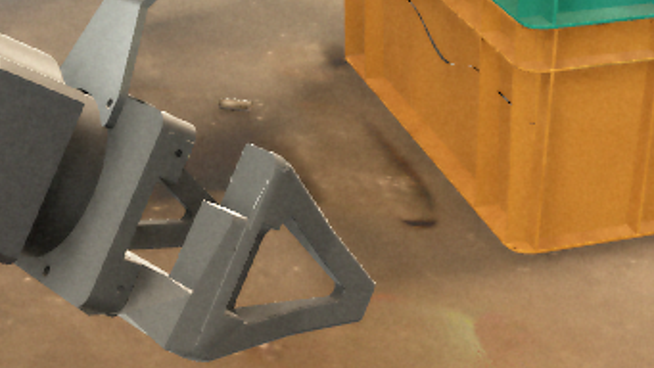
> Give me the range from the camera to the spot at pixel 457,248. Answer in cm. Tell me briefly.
106.4 cm from the camera.
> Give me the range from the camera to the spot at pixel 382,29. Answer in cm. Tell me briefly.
129.4 cm from the camera.
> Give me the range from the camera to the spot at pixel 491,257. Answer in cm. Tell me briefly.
105.2 cm from the camera.
